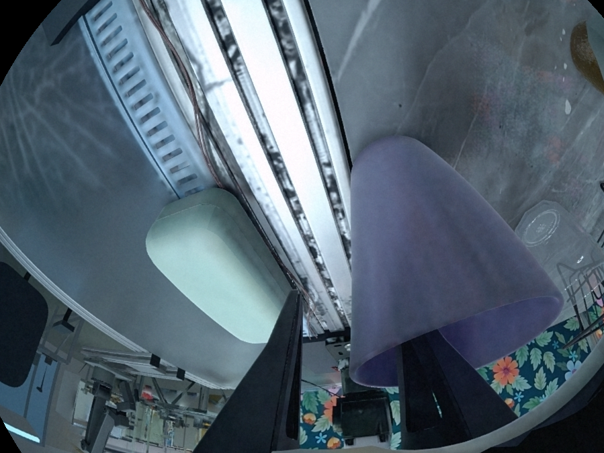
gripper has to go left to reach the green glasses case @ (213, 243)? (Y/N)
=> Y
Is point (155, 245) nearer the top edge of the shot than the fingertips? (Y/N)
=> Y
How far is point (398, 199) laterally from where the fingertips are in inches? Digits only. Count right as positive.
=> +0.6
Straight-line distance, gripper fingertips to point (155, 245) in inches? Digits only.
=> 5.0
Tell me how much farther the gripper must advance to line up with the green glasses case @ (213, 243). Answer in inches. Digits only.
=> 1.5
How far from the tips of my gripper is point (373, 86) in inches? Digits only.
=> 4.6
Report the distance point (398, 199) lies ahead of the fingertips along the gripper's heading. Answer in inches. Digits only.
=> 0.7
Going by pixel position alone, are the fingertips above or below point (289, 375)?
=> above
